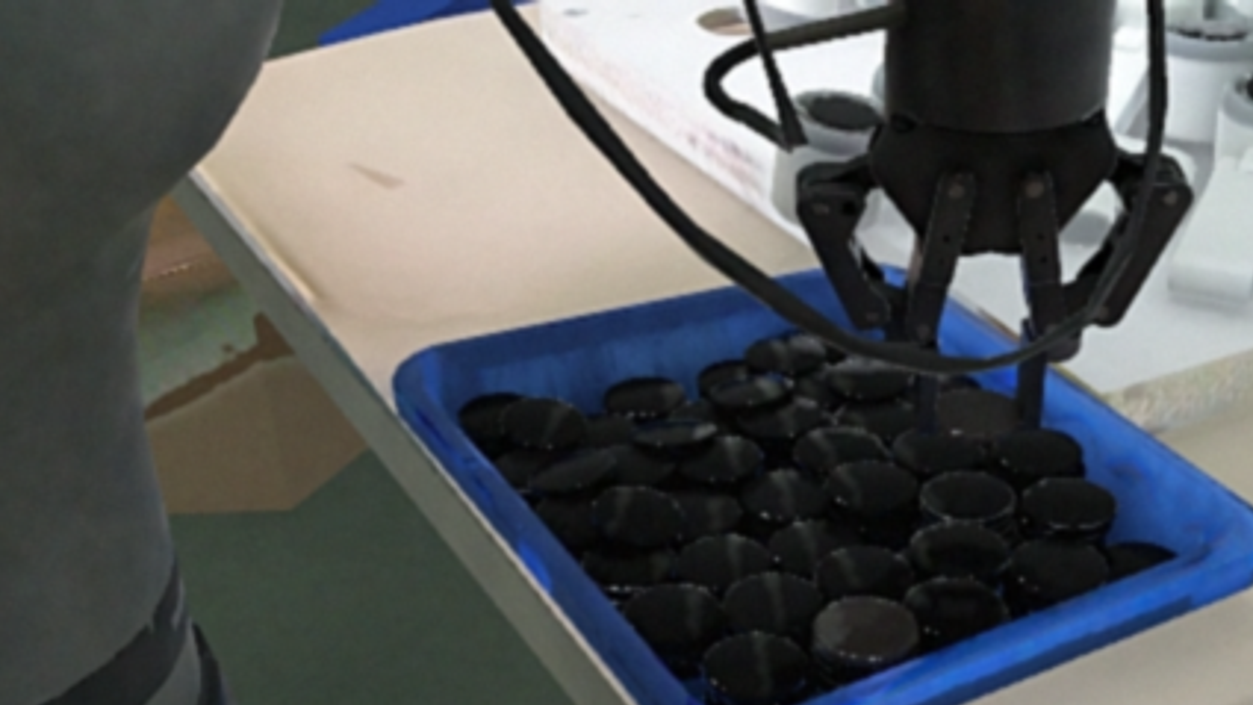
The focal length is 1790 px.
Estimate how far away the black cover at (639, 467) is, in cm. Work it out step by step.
Real size ~ 2.4 cm
Opposite edges: (616, 467), (675, 467)
Size in the image = 675 - 616 = 59 px
Distance = focal length * real size / size in the image = 1790 * 2.4 / 59 = 72.8 cm
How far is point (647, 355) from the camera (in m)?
0.819
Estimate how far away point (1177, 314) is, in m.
0.811
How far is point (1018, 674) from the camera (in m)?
0.607
